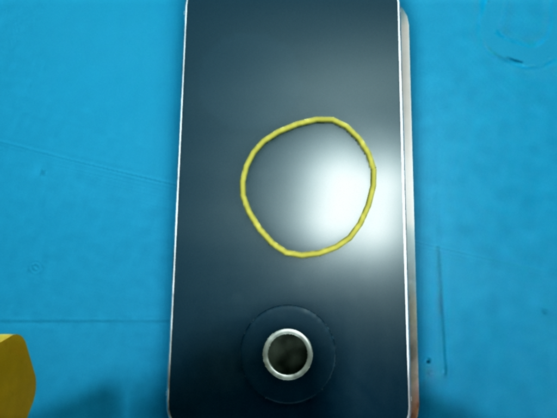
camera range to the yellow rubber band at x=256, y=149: 17.9 cm
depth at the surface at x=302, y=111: 18.2 cm
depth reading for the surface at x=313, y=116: 18.2 cm
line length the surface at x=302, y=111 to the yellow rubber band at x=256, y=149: 2.1 cm
